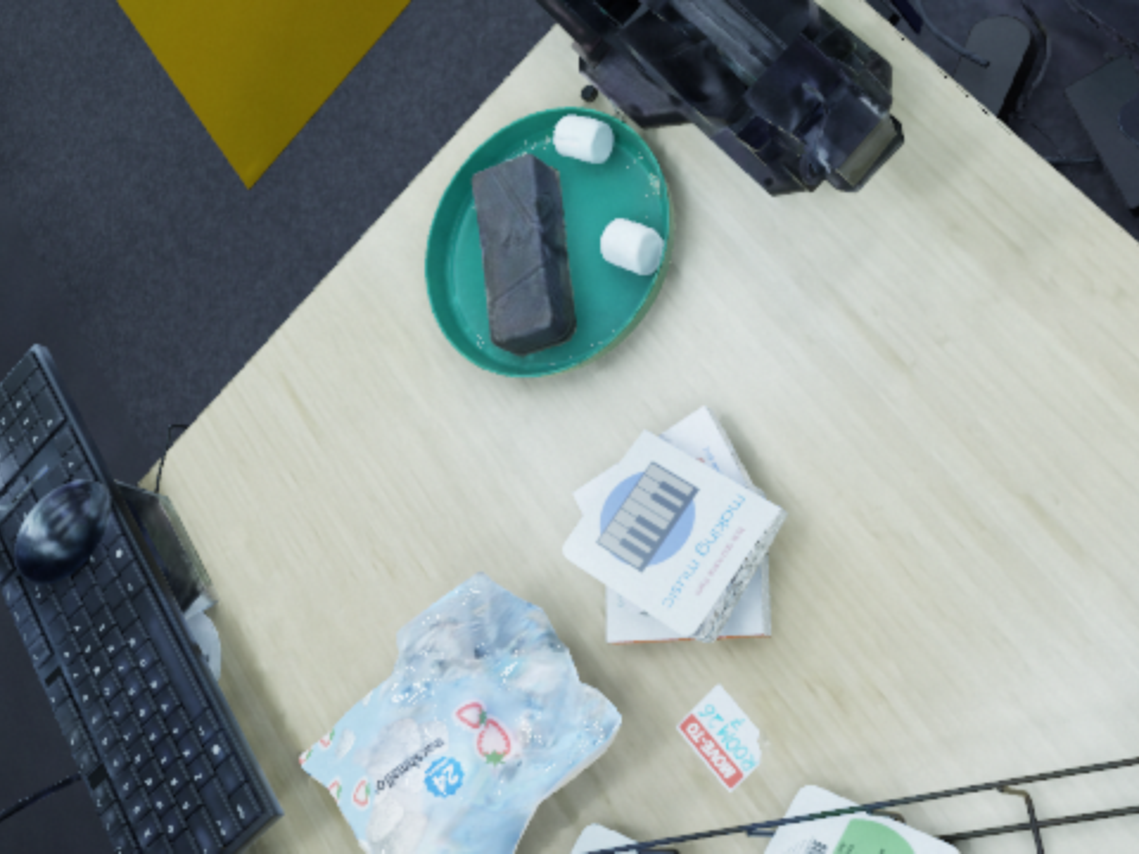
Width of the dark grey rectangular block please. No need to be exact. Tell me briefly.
About 6cm.
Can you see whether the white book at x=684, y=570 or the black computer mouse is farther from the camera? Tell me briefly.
The black computer mouse lies farther out.
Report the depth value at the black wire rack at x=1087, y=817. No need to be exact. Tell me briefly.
77cm or so.
